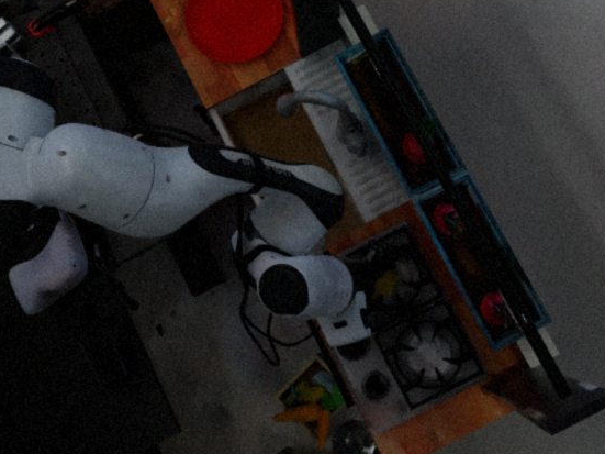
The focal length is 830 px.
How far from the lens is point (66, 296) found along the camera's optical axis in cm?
137.0

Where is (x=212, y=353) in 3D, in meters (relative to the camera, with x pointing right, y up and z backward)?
(-0.219, -0.307, -2.032)

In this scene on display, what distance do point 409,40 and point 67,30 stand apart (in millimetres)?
959

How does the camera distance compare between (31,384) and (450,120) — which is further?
(450,120)

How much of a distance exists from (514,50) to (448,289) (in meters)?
0.880

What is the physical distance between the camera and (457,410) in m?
1.411

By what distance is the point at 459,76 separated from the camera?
2073mm

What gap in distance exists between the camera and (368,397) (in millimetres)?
1414

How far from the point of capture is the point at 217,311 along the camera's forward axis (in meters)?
2.046

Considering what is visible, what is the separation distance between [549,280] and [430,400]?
2.309 ft

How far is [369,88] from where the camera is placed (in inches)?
53.42

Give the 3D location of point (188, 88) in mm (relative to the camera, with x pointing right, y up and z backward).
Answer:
(-293, 355, -2139)

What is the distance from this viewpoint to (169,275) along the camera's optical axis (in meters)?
2.071

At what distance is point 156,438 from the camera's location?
1.325 metres

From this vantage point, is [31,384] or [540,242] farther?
[540,242]

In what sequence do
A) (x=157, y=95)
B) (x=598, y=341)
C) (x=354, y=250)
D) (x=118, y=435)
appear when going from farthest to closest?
(x=157, y=95) → (x=598, y=341) → (x=354, y=250) → (x=118, y=435)

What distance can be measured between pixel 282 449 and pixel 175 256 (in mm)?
527
